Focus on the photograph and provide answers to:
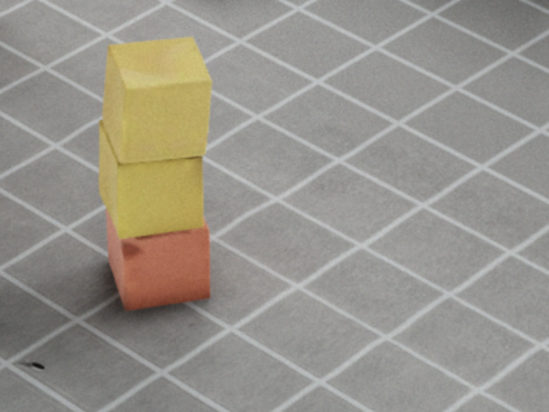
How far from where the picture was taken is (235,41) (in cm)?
138.4

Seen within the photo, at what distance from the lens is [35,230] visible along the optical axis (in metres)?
1.26

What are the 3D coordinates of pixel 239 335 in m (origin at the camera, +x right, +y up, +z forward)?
(-0.014, -0.051, 1.210)

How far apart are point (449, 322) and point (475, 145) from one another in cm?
12.5

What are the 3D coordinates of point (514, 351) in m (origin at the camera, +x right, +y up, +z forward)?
(0.094, -0.057, 1.204)

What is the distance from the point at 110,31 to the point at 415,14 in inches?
5.52

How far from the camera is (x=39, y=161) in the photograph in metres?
1.31

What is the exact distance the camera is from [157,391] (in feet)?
3.87

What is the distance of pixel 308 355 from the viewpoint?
1.20 metres

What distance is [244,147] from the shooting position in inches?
51.81

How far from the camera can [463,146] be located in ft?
4.32

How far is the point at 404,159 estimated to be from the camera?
131.0 cm

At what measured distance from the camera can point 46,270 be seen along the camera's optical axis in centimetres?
124.3

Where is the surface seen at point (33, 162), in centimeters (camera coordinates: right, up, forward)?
(-10.3, 1.9, 130.5)
